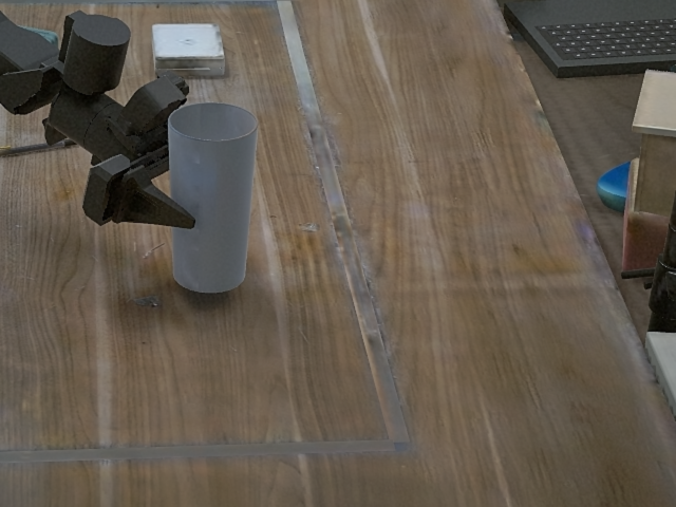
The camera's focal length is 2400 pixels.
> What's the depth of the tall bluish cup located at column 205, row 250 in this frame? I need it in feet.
7.6 ft from the camera.
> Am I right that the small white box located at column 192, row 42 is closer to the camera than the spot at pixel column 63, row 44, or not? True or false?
false
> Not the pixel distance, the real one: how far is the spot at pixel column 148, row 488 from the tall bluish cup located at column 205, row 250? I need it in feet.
About 1.1 ft apart.
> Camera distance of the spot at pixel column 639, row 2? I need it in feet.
Close to 10.7 ft.
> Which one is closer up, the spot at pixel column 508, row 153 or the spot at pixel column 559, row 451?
The spot at pixel column 559, row 451 is closer to the camera.
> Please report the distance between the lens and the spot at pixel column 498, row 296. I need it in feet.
7.8 ft from the camera.
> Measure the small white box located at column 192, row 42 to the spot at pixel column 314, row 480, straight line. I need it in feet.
Best guess: 3.0 ft.
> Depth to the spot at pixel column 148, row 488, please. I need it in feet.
About 6.8 ft.
